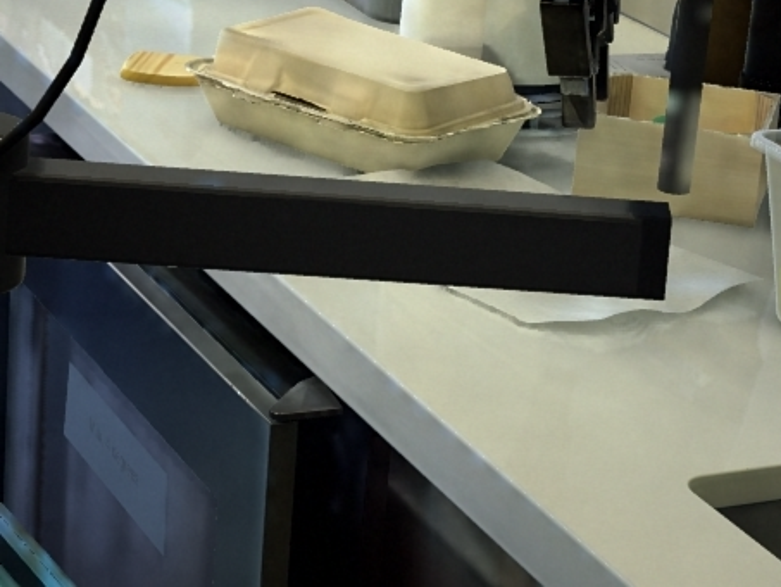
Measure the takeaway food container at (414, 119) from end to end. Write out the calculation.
Real size ≈ 22.4 cm
Opposite edges: (215, 48), (510, 144)
Size in the image = √((510 - 215)² + (144 - 48)²) = 310 px
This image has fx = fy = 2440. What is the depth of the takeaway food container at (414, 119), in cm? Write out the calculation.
Depth = focal length · real size / size in the image = 2440 · 22.4 / 310 = 176.3 cm
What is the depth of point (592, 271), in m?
0.728
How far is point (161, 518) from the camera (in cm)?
160.0
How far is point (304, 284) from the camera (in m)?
1.479
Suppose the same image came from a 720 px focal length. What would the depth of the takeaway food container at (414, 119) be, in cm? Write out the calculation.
Depth = focal length · real size / size in the image = 720 · 22.4 / 310 = 52.0 cm
